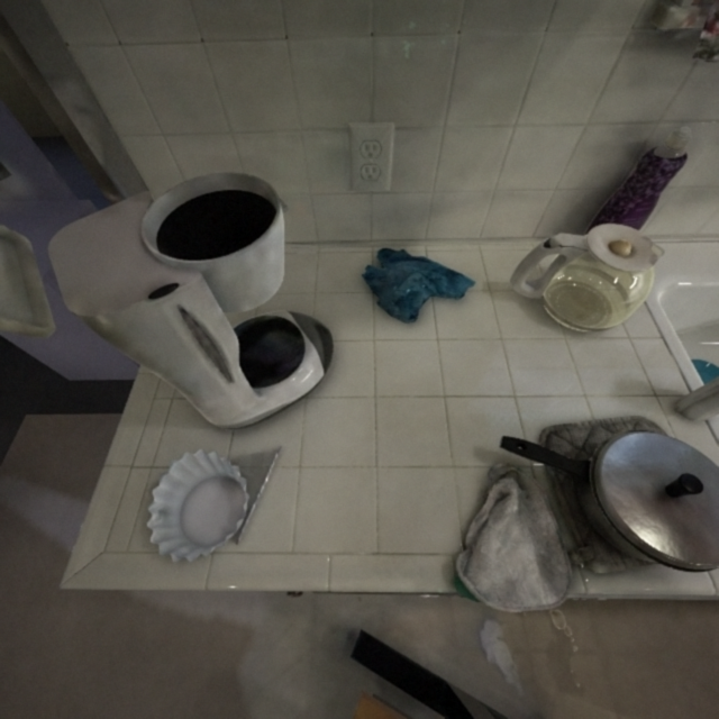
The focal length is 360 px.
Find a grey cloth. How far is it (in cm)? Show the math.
Position in the image: (528, 544)
Endpoints: (500, 610), (543, 490)
Size in the image = sqrt((543 - 500)^2 + (610 - 490)^2) = 127 px
Physical size: about 15.5 cm
Distance = focal length * physical size / size in the image = 360 * 15.5 / 127 = 43.9 cm
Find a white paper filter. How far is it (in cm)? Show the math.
Position in the image: (206, 503)
Endpoints: (213, 451), (217, 545)
Size in the image = sqrt((217 - 213)^2 + (545 - 451)^2) = 94 px
Physical size: about 12.5 cm
Distance = focal length * physical size / size in the image = 360 * 12.5 / 94 = 47.9 cm
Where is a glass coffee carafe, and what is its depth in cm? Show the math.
Position in the image: (593, 275)
Endpoints: (547, 238), (639, 305)
Size in the image = sqrt((639 - 547)^2 + (305 - 238)^2) = 114 px
Physical size: about 17.5 cm
Distance = focal length * physical size / size in the image = 360 * 17.5 / 114 = 55.3 cm
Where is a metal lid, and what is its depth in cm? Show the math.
Position in the image: (663, 479)
Endpoints: (656, 432), (656, 556)
Size in the image = 556 - 432 = 124 px
Physical size: about 15.2 cm
Distance = focal length * physical size / size in the image = 360 * 15.2 / 124 = 44.1 cm
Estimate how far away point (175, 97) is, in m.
0.536
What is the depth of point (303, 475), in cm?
52.4
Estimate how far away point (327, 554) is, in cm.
47.2
